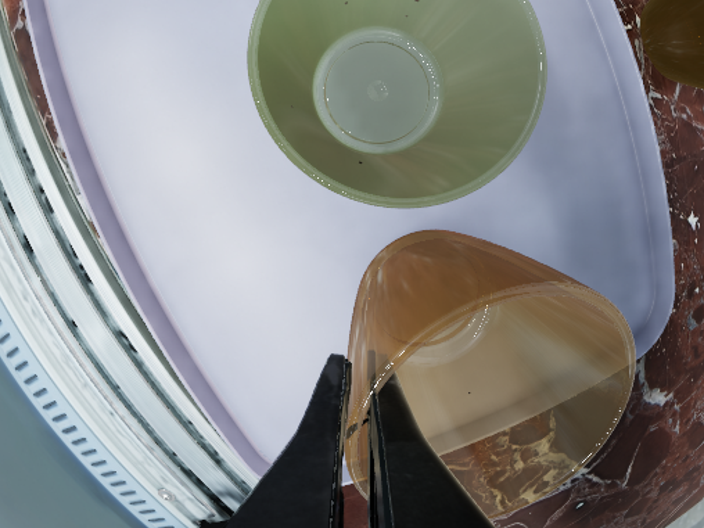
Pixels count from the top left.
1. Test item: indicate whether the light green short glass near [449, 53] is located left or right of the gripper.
right
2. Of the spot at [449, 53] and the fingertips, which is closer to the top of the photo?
The spot at [449, 53] is nearer the top of the photo than the fingertips.
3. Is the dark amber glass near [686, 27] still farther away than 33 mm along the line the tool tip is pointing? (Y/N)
Y
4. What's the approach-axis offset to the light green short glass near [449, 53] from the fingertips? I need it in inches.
Something like 3.3 in.
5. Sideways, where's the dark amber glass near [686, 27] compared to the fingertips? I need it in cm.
14.5 cm right, approximately.
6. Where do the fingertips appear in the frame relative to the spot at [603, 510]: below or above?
The fingertips appear above the spot at [603, 510] in the frame.
